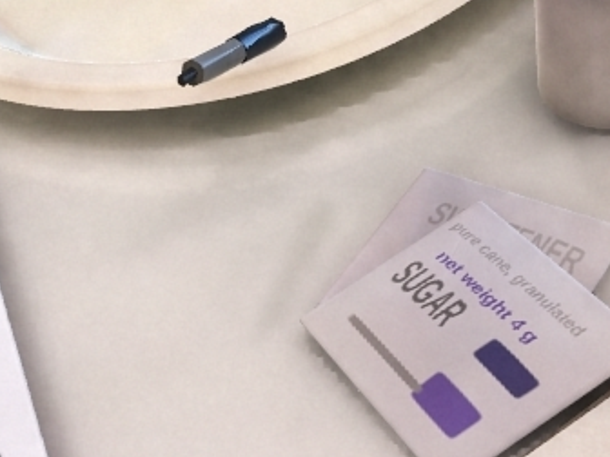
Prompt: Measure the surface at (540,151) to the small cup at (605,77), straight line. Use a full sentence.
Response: The 3D distance between the surface at (540,151) and the small cup at (605,77) comes to 24mm.

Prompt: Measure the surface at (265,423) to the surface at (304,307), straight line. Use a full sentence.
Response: The 3D distance between the surface at (265,423) and the surface at (304,307) comes to 32mm.

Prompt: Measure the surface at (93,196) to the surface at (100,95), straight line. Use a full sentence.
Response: The 3D distance between the surface at (93,196) and the surface at (100,95) comes to 26mm.

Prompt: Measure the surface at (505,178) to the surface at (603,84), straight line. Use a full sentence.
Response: The 3D distance between the surface at (505,178) and the surface at (603,84) comes to 31mm.

